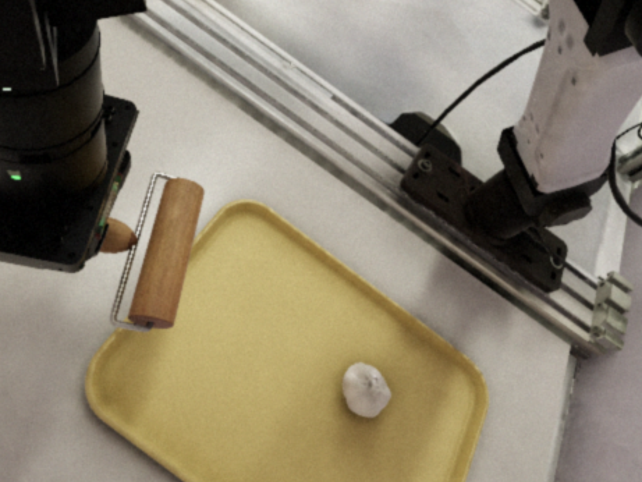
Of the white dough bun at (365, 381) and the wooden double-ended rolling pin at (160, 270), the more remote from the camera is the white dough bun.
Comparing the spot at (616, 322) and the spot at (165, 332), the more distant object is the spot at (616, 322).
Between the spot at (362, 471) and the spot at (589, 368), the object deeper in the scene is the spot at (589, 368).
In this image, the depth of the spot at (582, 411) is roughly 542 mm.
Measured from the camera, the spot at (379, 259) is 514 mm away.
